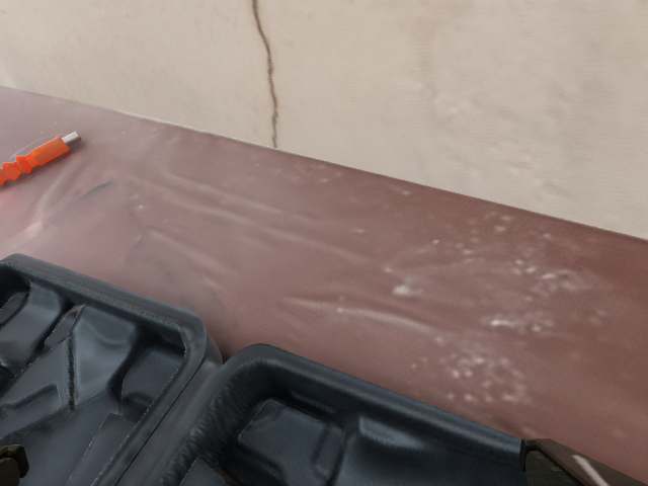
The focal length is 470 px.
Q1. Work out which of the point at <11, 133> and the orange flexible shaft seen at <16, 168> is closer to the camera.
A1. the orange flexible shaft seen at <16, 168>

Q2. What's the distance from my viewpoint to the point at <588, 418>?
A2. 0.163 m

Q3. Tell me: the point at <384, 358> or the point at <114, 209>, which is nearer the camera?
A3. the point at <384, 358>

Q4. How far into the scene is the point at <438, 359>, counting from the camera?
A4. 0.194 m

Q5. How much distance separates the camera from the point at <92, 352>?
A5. 0.239 m

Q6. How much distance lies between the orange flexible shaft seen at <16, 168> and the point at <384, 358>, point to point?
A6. 0.392 m

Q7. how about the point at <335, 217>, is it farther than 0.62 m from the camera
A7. no

